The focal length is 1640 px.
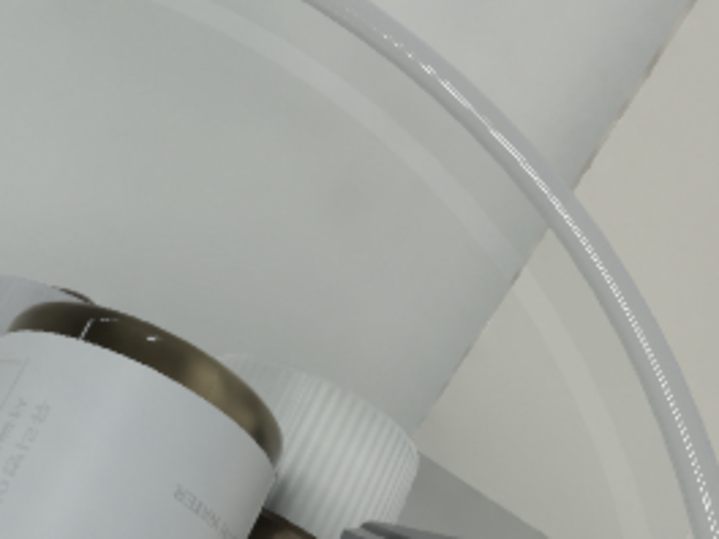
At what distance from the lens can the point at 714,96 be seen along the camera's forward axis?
0.581ft

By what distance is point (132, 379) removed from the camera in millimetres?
114

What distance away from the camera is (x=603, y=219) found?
171 millimetres

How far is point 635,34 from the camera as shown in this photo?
0.22 metres

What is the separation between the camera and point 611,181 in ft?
0.57

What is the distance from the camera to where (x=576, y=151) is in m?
0.21

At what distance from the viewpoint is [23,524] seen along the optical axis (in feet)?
0.36
